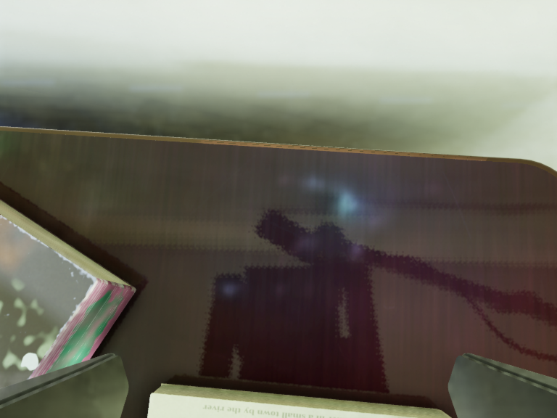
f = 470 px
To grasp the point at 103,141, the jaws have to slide left.
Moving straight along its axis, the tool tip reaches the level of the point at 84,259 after 7.0 centimetres.
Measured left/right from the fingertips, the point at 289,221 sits 0.2 centimetres to the right.
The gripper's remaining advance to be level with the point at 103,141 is 10.9 centimetres.
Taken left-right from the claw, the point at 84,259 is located 7.5 centimetres to the left.
